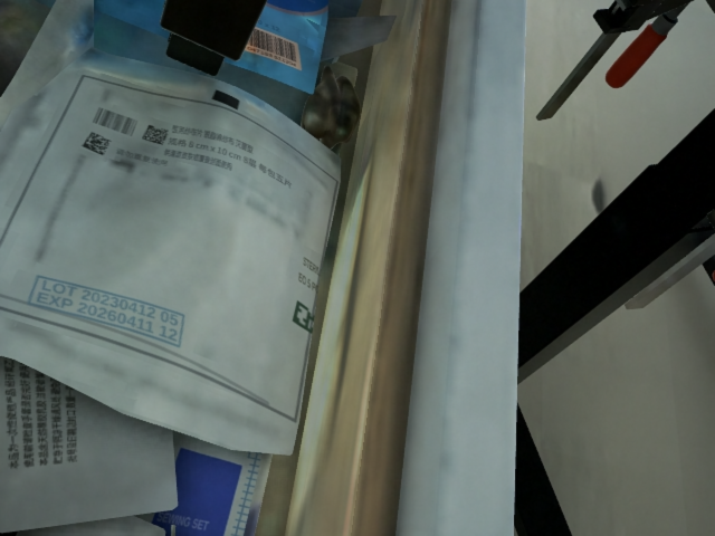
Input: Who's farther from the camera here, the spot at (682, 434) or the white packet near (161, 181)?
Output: The spot at (682, 434)
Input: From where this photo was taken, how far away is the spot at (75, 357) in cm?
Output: Approximately 21.0cm
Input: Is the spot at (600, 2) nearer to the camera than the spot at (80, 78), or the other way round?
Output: The spot at (80, 78)
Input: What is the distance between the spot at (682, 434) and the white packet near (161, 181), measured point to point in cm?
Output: Approximately 120.5cm
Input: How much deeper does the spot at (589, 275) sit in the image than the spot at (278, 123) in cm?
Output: Approximately 52.4cm
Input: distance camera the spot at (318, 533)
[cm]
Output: Approximately 22.1cm
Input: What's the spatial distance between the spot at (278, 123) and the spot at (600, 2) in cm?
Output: Approximately 173.3cm
